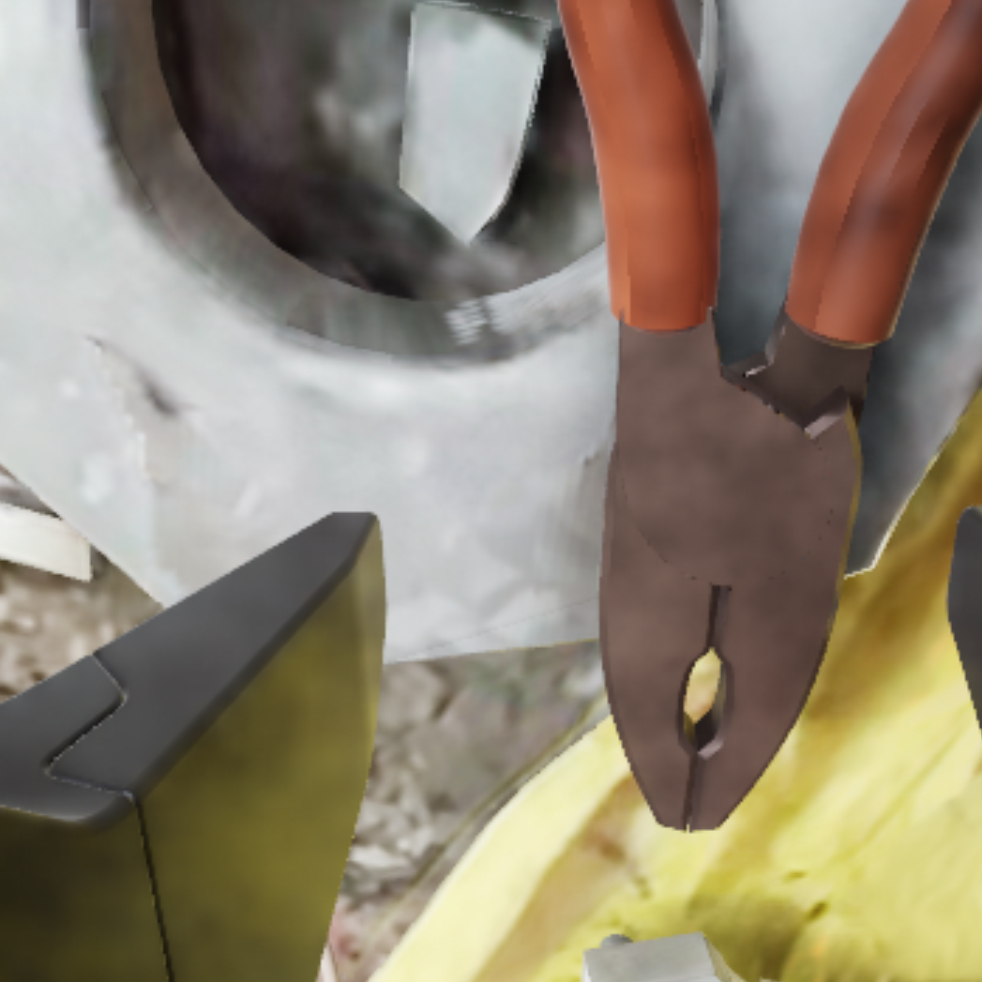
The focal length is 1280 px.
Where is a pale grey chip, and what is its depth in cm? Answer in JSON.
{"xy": [476, 125], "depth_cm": 18.3}
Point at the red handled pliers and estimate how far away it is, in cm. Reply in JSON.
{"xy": [687, 451], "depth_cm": 15.3}
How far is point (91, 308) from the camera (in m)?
0.164
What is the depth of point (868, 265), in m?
0.138
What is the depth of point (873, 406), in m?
0.166
